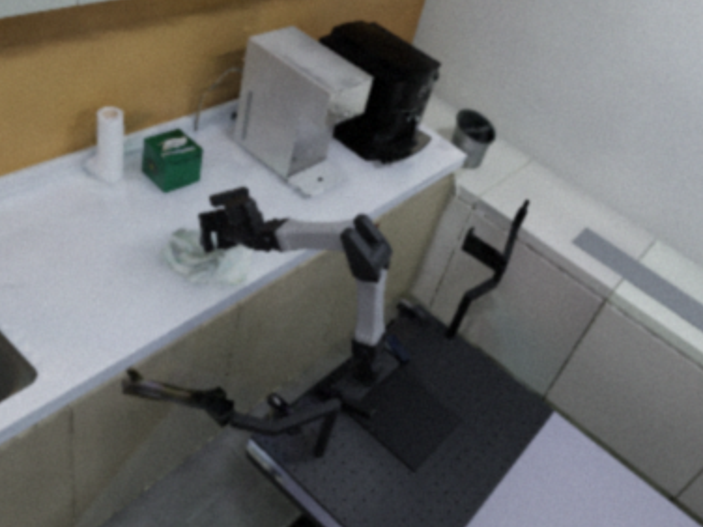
the spot at x=245, y=299 vs the grey trash bin at x=475, y=131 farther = grey trash bin at x=475, y=131
viewer distance to the green tissue box at x=178, y=165 (meters) = 2.01
the silver water dispenser at x=292, y=90 distance from viewpoint (meters) = 1.99
the spot at x=638, y=172 distance to camera (meters) = 2.58
